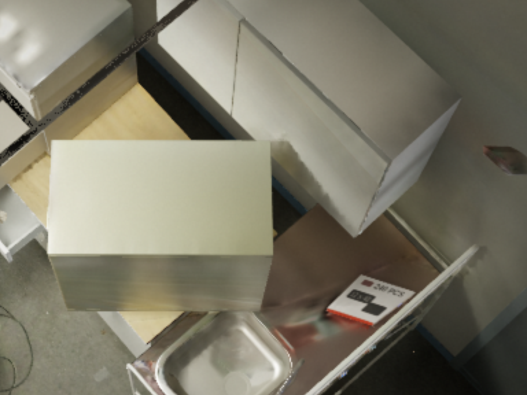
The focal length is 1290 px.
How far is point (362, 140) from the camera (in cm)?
368.7
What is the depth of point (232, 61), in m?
4.108
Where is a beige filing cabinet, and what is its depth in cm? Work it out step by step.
Location: (125, 206)
Edges: (46, 225), (273, 225)
Apparent size = 273 - 46 = 227 px
True size ~ 71.3 cm
Distance = focal length * true size / apparent size = 1290 * 71.3 / 227 = 405.2 cm
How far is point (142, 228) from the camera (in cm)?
406.1
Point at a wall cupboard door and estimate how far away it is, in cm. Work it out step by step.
Location: (345, 173)
Edges: (236, 63), (373, 200)
Apparent size = sqrt((373 - 236)**2 + (200 - 63)**2) = 194 px
True size ~ 61.2 cm
Distance = focal length * true size / apparent size = 1290 * 61.2 / 194 = 406.9 cm
